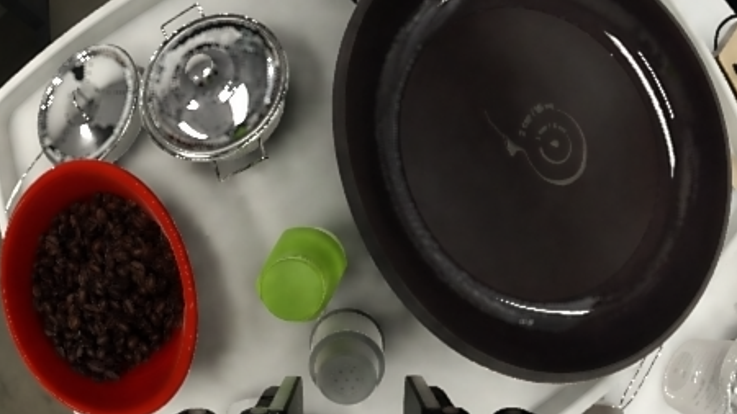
From the tips of the fingers, how far is it to the red bowl near x=122, y=396?
a. 7.0 centimeters
b. 10.5 centimeters
c. 15.7 centimeters
d. 23.6 centimeters
-> c
If the end effector travels 2 centimeters straight along where it's pointed, does it stop short of the round metal cookware near x=246, y=63?
a. Yes
b. No
-> a
What's the planar correction from the current tool axis to the round metal lid near x=97, y=125?
a. left 17.7 centimeters / up 14.2 centimeters
b. right 17.7 centimeters / down 14.2 centimeters
c. right 17.7 centimeters / up 14.2 centimeters
d. left 17.7 centimeters / down 14.2 centimeters
-> a
camera view, up or down, to get the fingers pointed at pixel x=392, y=246
a. down
b. up
-> b
Quick sanity check: is the grey shaker bottle near x=349, y=370 closer than 4 centimeters to the end effector tips?
a. No
b. Yes
-> b
Measure the sideways offset of pixel x=461, y=282 from the jaws.
a. right 7.0 centimeters
b. left 7.0 centimeters
-> a
The dark frying pan near x=506, y=185: how far in front of the fingers, along the direction the hand points?
a. 8.5 centimeters
b. 16.5 centimeters
c. 31.9 centimeters
-> a
